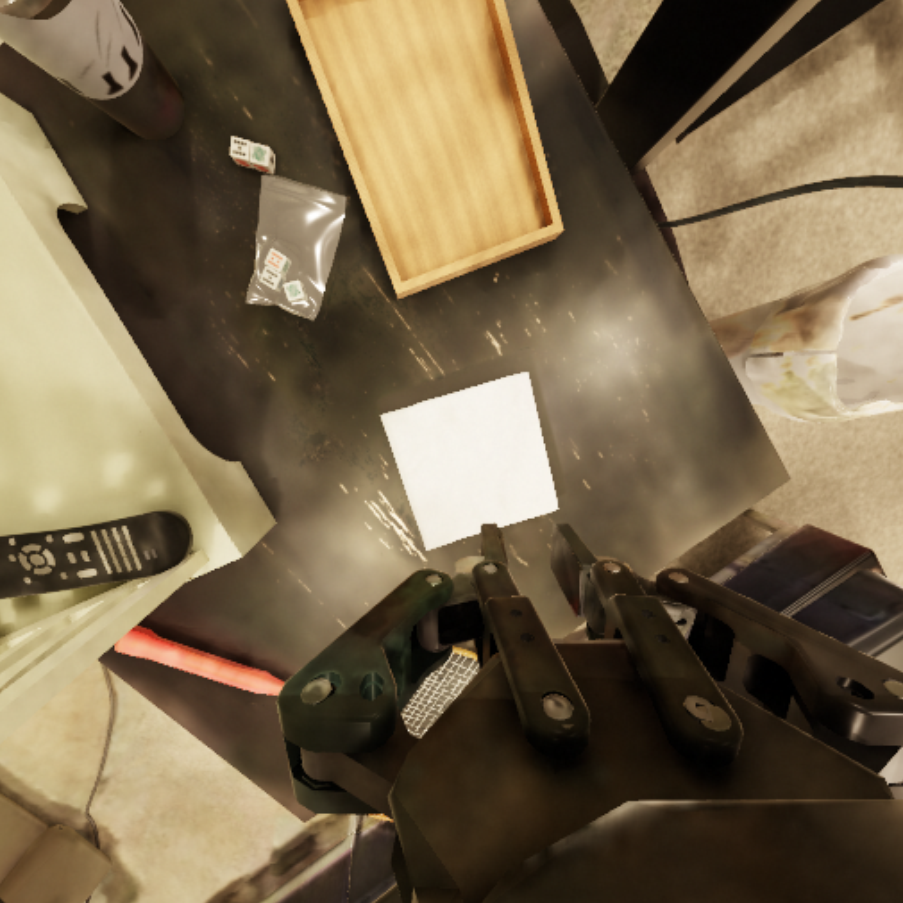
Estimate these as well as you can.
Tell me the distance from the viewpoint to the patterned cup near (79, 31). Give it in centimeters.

Depth: 24.0 cm.

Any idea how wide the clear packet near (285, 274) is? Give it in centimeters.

7.3 cm or so.

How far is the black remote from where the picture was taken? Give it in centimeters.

Around 31.5 cm.

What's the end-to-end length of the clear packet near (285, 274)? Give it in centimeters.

Probably 11.0 cm.

